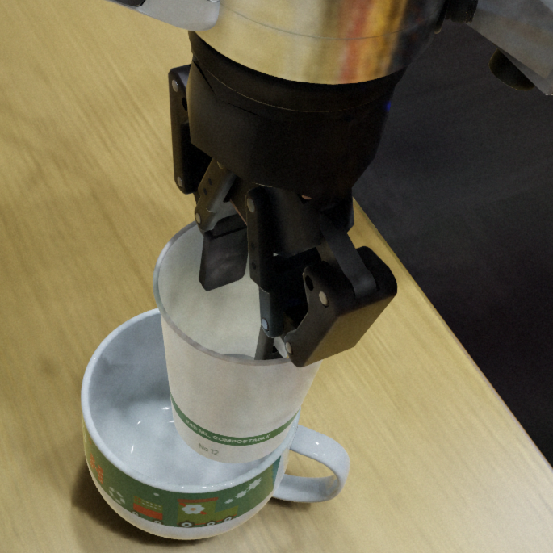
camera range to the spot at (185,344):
45.2 centimeters
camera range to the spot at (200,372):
46.2 centimeters
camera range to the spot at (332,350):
41.7 centimeters
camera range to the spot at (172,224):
76.9 centimeters
